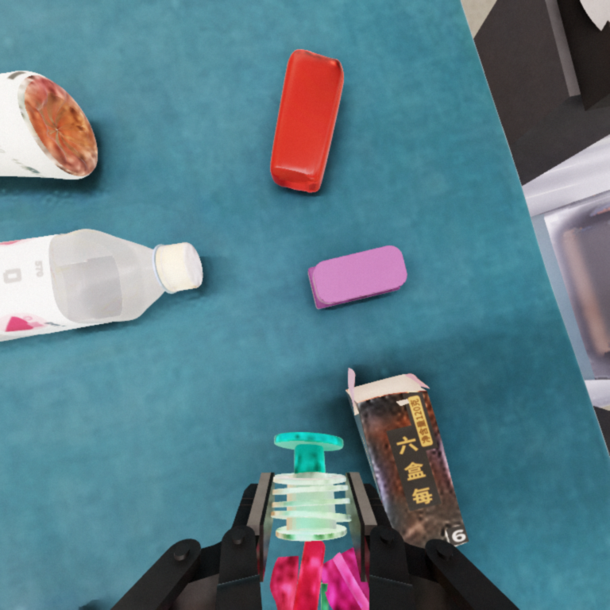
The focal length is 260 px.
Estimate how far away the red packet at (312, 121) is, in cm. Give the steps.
Physical size ≈ 4.2 cm
Edges: (278, 115), (334, 126)
Apparent size = sqrt((334 - 278)^2 + (126 - 115)^2) = 57 px
Depth = focal length * physical size / apparent size = 260 * 4.2 / 57 = 19.2 cm
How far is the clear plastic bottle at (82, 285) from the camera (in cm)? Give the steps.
Physical size ≈ 6.2 cm
Edges: (74, 231), (89, 325)
Apparent size = sqrt((89 - 74)^2 + (325 - 231)^2) = 95 px
Depth = focal length * physical size / apparent size = 260 * 6.2 / 95 = 17.0 cm
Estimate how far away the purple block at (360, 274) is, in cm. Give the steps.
Physical size ≈ 6.8 cm
Edges: (311, 287), (405, 264)
Apparent size = sqrt((405 - 311)^2 + (287 - 264)^2) = 97 px
Depth = focal length * physical size / apparent size = 260 * 6.8 / 97 = 18.2 cm
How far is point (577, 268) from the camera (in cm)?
36.1
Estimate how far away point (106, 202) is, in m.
0.220
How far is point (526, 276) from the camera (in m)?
0.218
